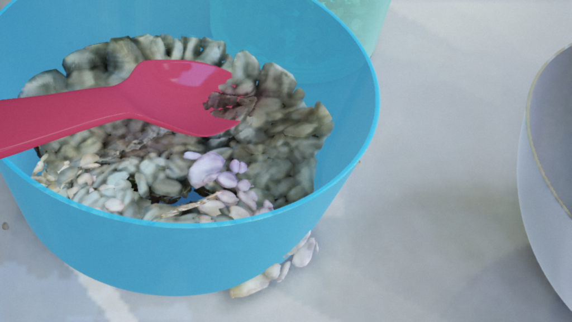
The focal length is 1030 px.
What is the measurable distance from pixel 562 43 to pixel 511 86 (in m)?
0.04

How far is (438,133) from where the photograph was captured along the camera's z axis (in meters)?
0.37

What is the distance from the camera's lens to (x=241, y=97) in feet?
1.16

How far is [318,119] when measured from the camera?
1.113ft

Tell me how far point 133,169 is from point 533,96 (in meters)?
0.12

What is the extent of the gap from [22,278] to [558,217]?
153mm

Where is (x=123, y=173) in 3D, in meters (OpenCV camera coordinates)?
(-0.051, 0.004, 0.321)

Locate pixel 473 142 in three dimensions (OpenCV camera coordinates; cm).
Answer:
(6.7, -0.7, 37.1)

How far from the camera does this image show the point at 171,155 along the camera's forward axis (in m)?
0.33

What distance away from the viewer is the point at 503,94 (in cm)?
39.3

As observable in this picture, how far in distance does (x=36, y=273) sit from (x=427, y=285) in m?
0.12

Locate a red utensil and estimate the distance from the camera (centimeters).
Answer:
(181,112), 34.1 centimeters

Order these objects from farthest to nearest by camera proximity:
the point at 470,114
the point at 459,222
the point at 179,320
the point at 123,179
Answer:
the point at 470,114 → the point at 459,222 → the point at 123,179 → the point at 179,320

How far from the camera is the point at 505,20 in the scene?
432 mm

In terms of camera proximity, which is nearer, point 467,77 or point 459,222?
point 459,222

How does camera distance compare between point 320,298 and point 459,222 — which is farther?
point 459,222

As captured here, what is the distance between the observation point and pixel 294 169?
329 mm

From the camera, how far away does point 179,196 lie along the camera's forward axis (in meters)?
0.33
